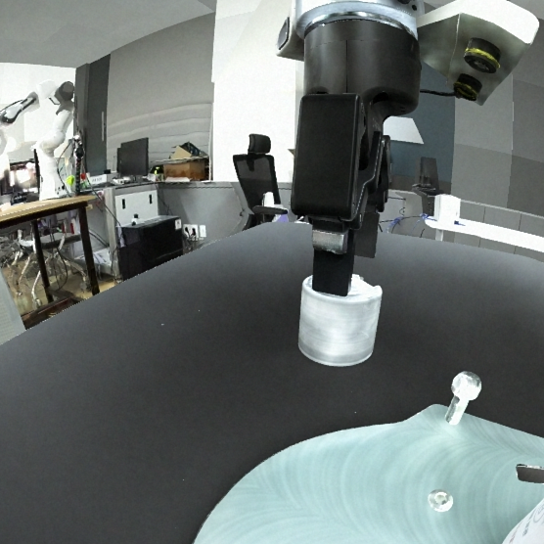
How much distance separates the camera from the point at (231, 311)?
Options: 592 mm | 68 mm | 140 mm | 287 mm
287 mm
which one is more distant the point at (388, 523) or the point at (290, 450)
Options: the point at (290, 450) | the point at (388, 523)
the point at (290, 450)
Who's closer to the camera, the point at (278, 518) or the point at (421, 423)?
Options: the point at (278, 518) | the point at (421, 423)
the point at (278, 518)
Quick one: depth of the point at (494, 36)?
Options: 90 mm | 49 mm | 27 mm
90 mm
